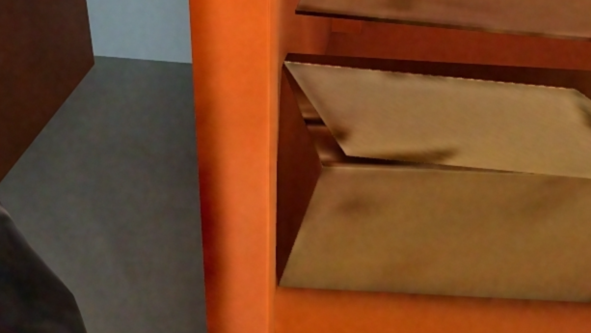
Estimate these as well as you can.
**what depth is point column 420, row 140 at
Measure in millimeters.**
558

**Which one's further back, point column 434, row 309 or point column 57, row 319?**
point column 434, row 309

**Camera distance of the brown cardboard box at column 348, row 187, in millimeters?**
580

**If I drew a straight line from point column 86, row 9 to point column 57, row 194, how long would it be, in millimeters?**
386

**Give me the range from the camera to point column 367, row 187. Measure in millimeters.**
578

**Assess if point column 513, row 241 is at a larger distance from the camera than point column 57, row 194.**
No.

**Given 2900 millimeters, is point column 86, row 9 nearer the camera than that?**
Yes.

